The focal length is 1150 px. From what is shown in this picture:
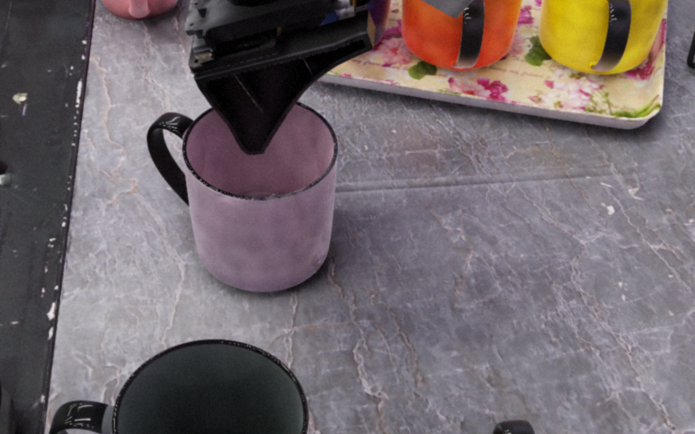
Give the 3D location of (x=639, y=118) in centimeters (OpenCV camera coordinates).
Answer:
(19.8, -6.7, 79.5)

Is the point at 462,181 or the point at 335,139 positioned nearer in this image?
the point at 335,139

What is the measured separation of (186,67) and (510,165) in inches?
9.79

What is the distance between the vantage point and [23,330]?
2.187ft

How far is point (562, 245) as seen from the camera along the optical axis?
734 millimetres

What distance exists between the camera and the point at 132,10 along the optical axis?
853 millimetres

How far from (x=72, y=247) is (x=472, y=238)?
0.831 feet

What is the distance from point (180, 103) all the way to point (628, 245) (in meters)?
0.32

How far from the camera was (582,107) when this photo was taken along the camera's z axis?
0.82m

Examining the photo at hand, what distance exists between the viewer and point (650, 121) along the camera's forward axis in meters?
0.82

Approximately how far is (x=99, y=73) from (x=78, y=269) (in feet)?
0.63

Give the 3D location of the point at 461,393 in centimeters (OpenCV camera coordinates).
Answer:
(6.5, 10.0, 65.0)

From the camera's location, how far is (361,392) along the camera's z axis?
648 mm

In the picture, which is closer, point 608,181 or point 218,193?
point 218,193

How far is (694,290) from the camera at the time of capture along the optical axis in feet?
2.33

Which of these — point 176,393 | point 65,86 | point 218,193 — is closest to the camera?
point 176,393

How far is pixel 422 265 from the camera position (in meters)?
0.72
